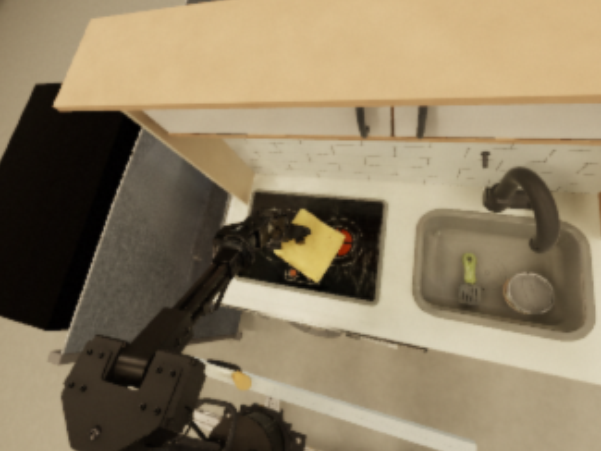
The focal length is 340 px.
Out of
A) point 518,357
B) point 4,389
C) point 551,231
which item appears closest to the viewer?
point 551,231

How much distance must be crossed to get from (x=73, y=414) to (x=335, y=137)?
0.343 meters

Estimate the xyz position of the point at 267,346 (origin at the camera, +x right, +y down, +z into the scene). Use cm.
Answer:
(-14.4, 43.6, 133.0)

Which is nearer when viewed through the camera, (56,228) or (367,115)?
(367,115)

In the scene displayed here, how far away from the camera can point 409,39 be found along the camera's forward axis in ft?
0.775

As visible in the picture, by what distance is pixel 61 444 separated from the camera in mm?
1436

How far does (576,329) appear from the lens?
21.32 inches

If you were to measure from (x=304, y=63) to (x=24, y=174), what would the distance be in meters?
0.806

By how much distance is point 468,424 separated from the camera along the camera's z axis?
3.719 feet

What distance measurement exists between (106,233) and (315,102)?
54.4 cm

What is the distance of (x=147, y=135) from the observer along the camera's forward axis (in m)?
0.683

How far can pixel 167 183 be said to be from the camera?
0.778 metres

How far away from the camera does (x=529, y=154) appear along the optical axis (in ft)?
1.597

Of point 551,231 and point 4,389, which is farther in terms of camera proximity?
point 4,389

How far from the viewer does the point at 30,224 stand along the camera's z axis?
69.0cm

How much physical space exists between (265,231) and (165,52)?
262mm

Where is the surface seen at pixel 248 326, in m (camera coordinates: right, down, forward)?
(-0.220, 0.374, 1.365)

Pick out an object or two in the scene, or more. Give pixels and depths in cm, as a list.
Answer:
- round patterned container (527, 298): 60.6 cm
